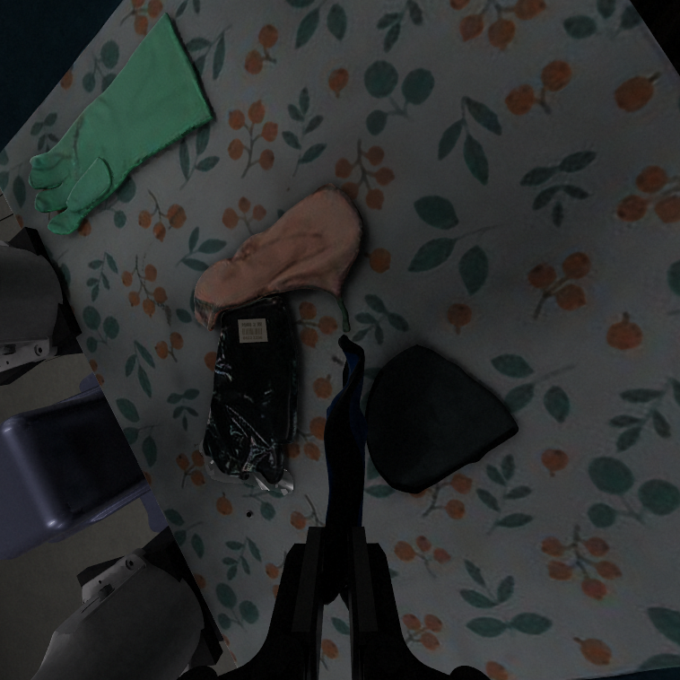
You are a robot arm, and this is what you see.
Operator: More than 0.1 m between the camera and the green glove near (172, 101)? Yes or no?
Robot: yes
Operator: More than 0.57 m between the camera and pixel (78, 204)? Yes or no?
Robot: no
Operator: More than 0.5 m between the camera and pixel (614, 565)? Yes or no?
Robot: no
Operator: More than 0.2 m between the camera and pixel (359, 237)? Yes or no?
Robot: yes
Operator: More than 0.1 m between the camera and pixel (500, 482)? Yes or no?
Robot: yes
